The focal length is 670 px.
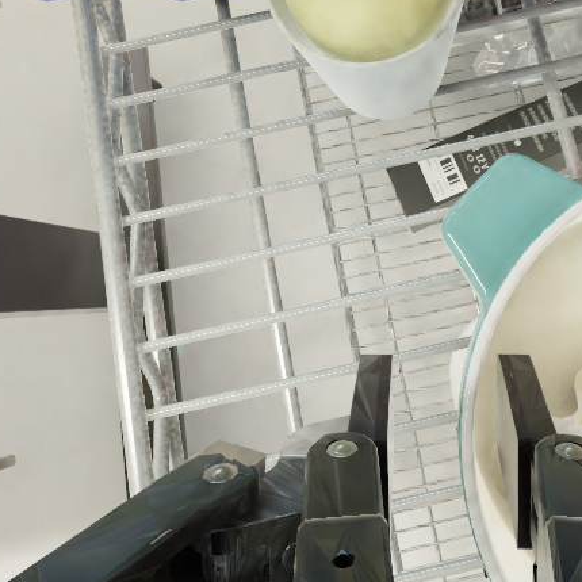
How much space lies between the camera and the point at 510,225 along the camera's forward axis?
0.145 metres

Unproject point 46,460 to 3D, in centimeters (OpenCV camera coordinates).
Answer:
(-30.2, 20.4, 100.4)

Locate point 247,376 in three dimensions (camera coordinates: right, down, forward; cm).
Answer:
(-4.8, 10.4, 95.2)

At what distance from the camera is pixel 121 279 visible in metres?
0.222

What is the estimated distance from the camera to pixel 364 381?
0.478 feet

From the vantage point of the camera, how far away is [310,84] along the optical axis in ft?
3.084

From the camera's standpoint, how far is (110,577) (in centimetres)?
9.8

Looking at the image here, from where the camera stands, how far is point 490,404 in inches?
7.83

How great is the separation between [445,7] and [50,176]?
95.0 cm

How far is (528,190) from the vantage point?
0.473 feet

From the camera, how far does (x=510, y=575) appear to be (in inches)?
6.01

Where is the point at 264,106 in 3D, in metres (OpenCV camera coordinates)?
(-0.035, -0.270, 0.953)

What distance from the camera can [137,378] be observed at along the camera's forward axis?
22.2cm
